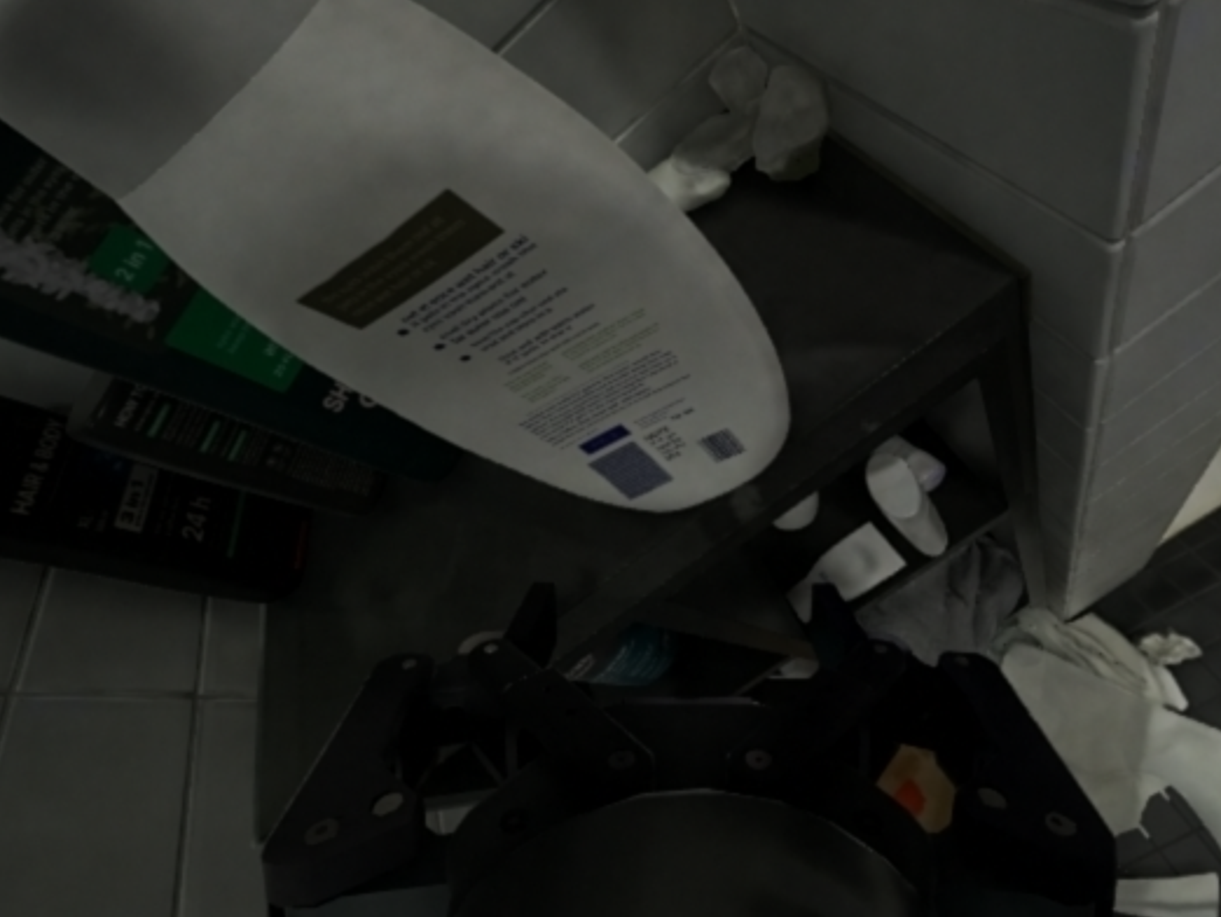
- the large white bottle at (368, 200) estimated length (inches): 7.2
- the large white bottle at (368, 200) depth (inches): 4.4
